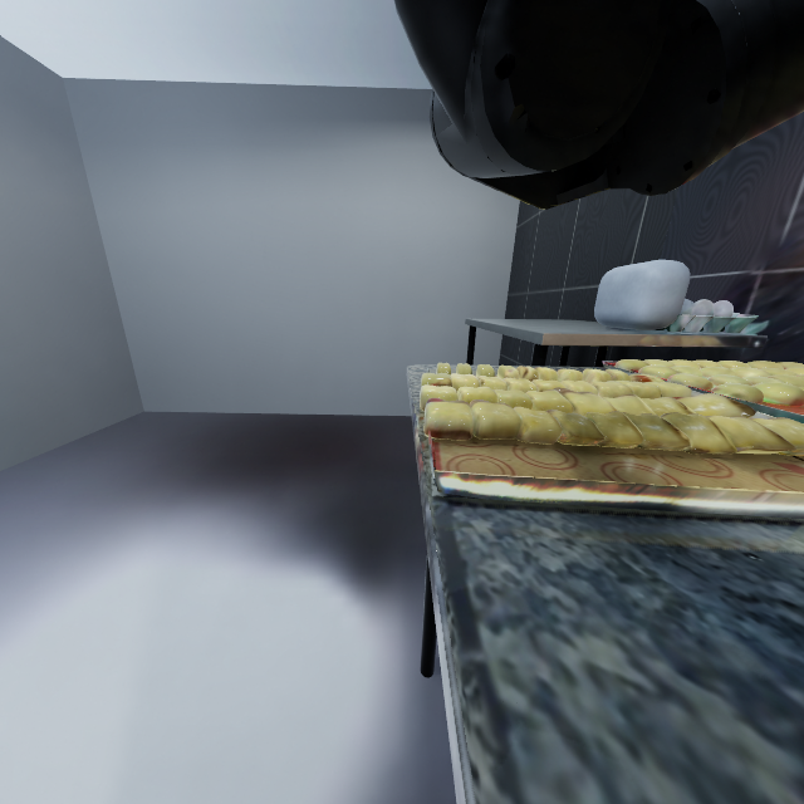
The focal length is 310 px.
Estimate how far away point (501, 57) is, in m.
0.117
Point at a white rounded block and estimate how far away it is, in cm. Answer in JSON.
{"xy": [643, 295], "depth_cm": 66.5}
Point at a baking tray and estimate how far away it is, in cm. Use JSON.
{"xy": [744, 479], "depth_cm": 21.4}
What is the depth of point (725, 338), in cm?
66.8
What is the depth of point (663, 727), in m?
0.088
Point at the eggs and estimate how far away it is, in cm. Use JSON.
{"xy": [697, 314], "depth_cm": 67.7}
